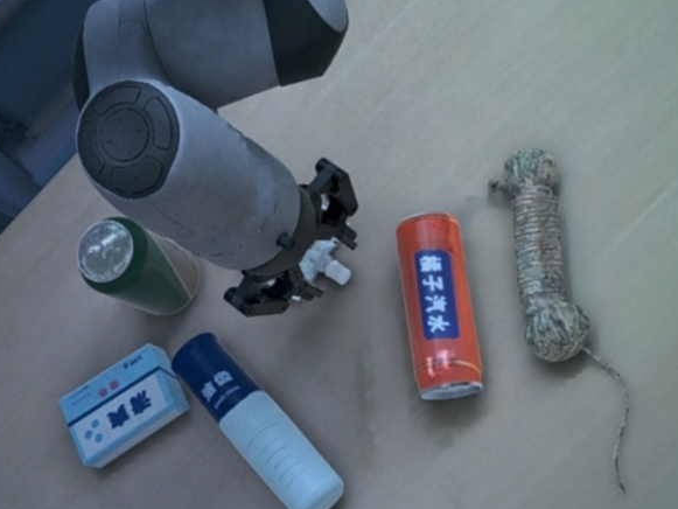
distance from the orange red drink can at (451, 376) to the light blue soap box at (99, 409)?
12.6 in.
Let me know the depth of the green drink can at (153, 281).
46.1 in.
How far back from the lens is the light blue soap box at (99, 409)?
47.9 in.
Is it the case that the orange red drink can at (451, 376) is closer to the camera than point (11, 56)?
Yep.
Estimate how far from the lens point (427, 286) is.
43.8 in.
